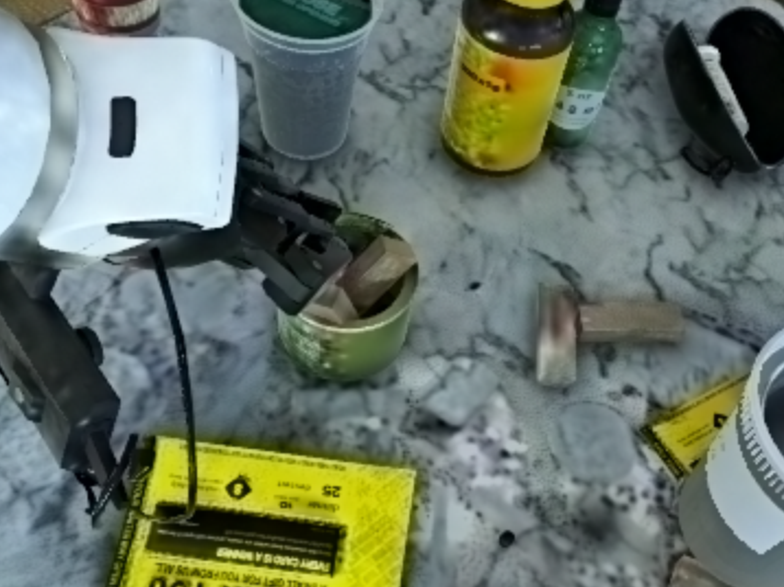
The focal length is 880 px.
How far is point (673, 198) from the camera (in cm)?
70.0
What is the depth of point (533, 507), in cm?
53.4
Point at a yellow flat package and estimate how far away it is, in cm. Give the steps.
Position in the image: (206, 581)
Edge pixels: (120, 530), (402, 568)
Apparent size = sqrt((402 - 120)^2 + (568 - 530)^2) = 285 px
Physical size ≈ 15.3 cm
Distance from the camera = focal length * physical size / apparent size = 880 * 15.3 / 285 = 47.2 cm
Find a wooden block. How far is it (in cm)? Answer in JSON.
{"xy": [557, 336], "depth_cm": 58.8}
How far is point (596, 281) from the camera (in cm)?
64.0
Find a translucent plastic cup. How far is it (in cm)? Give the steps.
Position in the image: (294, 73)
Edge pixels: (252, 64), (367, 35)
Apparent size = sqrt((367 - 252)^2 + (64 - 35)^2) = 119 px
Physical size ≈ 8.1 cm
Distance from the camera = focal length * physical size / apparent size = 880 * 8.1 / 119 = 59.9 cm
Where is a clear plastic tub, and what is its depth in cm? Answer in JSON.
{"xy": [747, 535], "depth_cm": 45.7}
